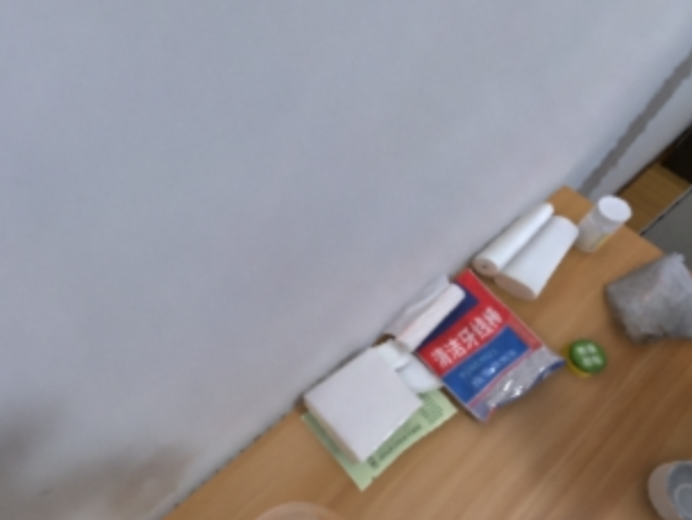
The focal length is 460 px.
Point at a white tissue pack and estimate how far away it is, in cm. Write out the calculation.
Position in the image: (377, 398)
Endpoints: (326, 433), (396, 373)
Size in pixels = sqrt((396 - 326)^2 + (433 - 373)^2) = 92 px
Real size ≈ 9.6 cm
Depth = focal length * real size / size in pixels = 460 * 9.6 / 92 = 48.0 cm
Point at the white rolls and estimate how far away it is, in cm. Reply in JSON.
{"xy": [534, 253], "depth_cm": 57.0}
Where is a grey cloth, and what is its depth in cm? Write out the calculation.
Position in the image: (679, 303)
Endpoints: (639, 268), (674, 338)
Size in pixels = sqrt((674 - 639)^2 + (338 - 268)^2) = 78 px
Real size ≈ 9.2 cm
Depth = focal length * real size / size in pixels = 460 * 9.2 / 78 = 54.3 cm
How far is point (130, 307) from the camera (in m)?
0.185
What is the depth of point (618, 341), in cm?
54.6
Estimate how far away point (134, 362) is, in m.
0.217
